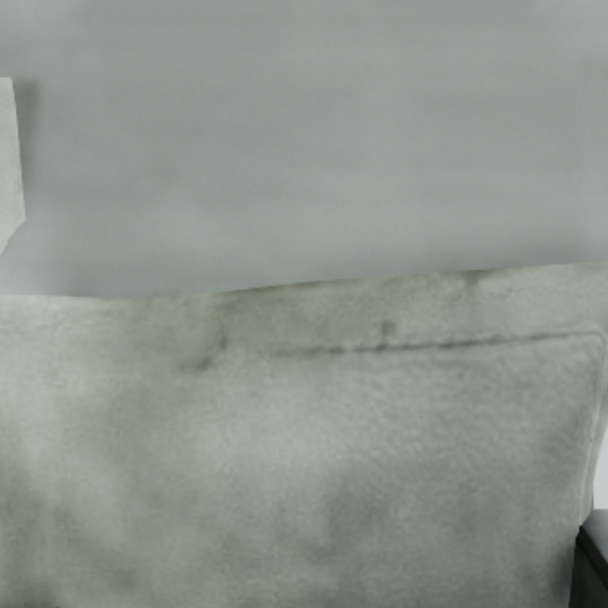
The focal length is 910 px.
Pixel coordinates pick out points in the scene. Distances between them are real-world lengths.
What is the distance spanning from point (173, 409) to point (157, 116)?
0.06 m

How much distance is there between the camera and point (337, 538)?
7.6 centimetres

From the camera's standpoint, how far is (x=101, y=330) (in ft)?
0.22

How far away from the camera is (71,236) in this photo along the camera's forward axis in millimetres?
119

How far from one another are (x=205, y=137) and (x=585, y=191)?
4.8 cm

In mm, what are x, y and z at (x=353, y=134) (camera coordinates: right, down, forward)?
(6, -21, 117)

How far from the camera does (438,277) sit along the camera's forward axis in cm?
7.8

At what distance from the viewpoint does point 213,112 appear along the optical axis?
117mm

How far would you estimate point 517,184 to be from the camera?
0.384 feet

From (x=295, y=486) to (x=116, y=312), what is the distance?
0.02 m

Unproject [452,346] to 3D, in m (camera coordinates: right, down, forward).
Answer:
(0.013, 0.004, 0.078)

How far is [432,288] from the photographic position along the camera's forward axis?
0.08 m

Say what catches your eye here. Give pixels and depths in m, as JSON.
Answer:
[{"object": "single tea bag", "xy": [360, 490], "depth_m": 0.076}]

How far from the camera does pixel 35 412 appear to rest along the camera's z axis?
6.7cm
